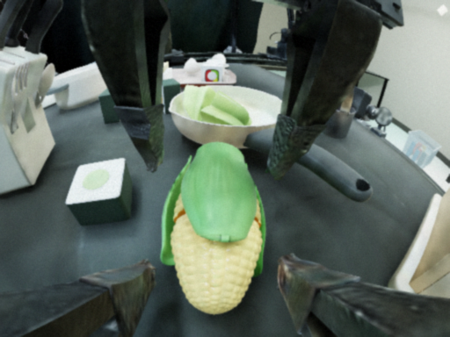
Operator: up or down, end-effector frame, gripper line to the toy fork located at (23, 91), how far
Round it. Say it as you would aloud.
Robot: Up: nine centimetres
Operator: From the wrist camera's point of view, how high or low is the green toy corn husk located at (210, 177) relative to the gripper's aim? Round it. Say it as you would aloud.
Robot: Up: three centimetres
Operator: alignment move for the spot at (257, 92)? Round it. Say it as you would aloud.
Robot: Right: four centimetres and up: nine centimetres
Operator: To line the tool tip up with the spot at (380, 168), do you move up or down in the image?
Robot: Up
